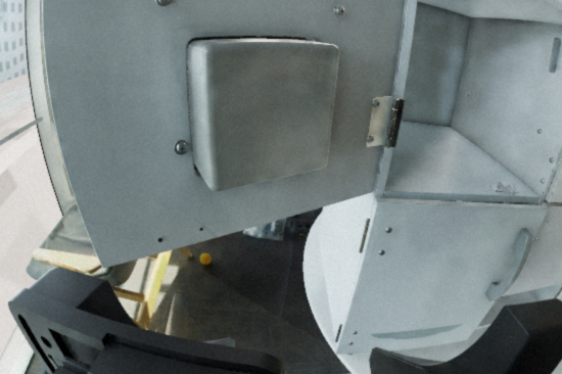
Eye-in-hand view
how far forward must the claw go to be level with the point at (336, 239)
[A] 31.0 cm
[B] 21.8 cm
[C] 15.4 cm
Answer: A
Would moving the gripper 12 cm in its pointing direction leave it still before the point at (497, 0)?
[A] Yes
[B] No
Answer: A
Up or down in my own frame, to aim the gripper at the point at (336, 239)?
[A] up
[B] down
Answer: B
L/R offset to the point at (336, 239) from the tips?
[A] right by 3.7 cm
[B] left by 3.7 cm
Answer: A
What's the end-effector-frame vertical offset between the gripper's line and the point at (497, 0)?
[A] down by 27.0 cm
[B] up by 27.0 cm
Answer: B
